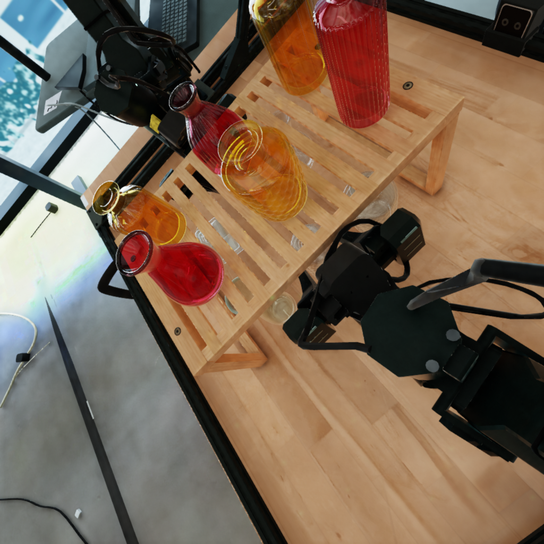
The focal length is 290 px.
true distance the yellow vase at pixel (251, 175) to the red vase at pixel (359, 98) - 12.8 cm
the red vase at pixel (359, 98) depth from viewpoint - 26.9 cm
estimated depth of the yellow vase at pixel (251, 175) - 25.4 cm
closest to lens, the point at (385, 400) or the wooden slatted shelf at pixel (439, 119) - the wooden slatted shelf at pixel (439, 119)
